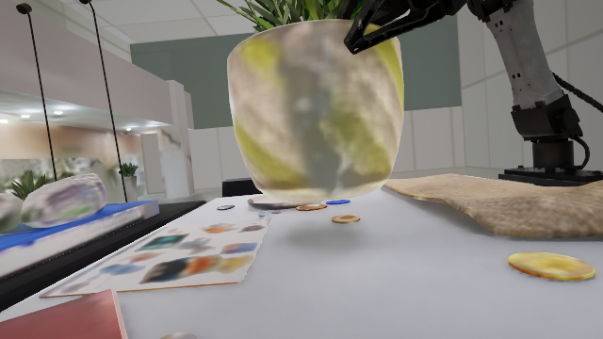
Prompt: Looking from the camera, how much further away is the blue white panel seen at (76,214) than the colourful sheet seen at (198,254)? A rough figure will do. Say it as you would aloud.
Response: Ten inches

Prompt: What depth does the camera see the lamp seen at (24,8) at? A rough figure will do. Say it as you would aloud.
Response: Thirty-one inches

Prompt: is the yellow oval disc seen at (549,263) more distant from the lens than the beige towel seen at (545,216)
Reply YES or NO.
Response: NO

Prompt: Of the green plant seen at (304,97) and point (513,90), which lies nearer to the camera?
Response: The green plant seen at (304,97)

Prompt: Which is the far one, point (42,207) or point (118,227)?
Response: Point (118,227)

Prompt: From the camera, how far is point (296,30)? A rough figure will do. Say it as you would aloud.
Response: Nine inches

